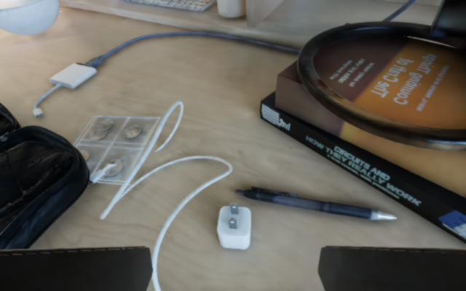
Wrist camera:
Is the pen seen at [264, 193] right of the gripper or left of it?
Right.

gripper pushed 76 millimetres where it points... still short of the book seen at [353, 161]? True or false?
True.

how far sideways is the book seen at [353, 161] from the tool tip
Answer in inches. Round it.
5 inches to the right.

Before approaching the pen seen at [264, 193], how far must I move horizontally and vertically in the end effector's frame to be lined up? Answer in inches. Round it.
1 inch to the right / 2 inches down.

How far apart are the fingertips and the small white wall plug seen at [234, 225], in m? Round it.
0.11 metres.

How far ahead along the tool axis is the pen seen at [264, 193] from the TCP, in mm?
137 millimetres.

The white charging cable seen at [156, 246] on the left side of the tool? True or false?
True.

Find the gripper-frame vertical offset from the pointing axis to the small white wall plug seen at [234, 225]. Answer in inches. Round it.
2 inches down.

